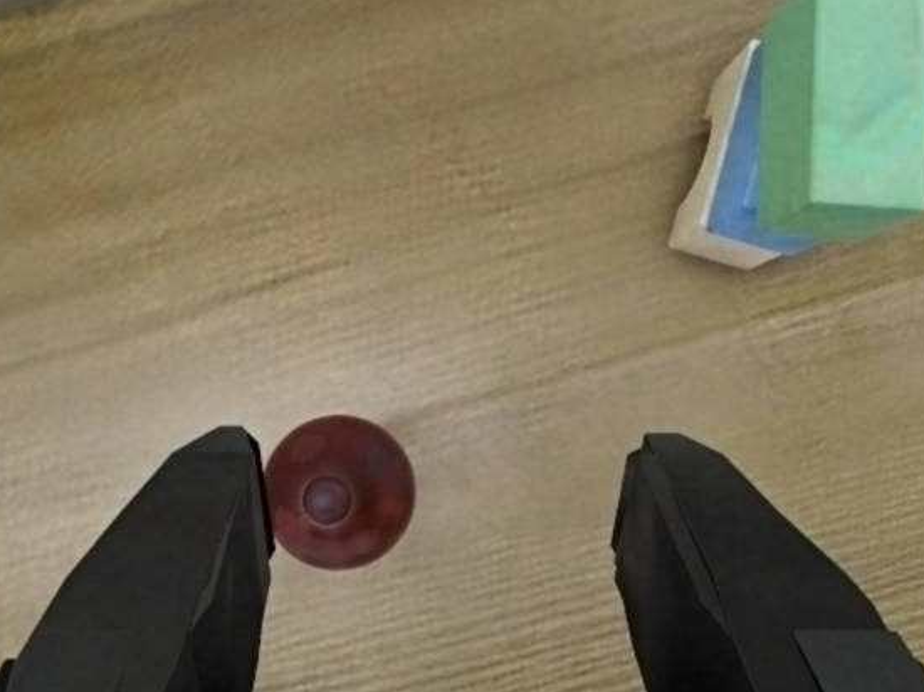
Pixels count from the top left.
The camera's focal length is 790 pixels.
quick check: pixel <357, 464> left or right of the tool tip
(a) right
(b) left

b

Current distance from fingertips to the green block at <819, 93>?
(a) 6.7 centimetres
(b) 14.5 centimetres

b

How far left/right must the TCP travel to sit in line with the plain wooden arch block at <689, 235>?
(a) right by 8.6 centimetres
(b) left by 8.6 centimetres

a

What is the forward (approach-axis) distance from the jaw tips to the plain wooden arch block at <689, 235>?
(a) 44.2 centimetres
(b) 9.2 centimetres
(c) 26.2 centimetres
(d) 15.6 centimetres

d

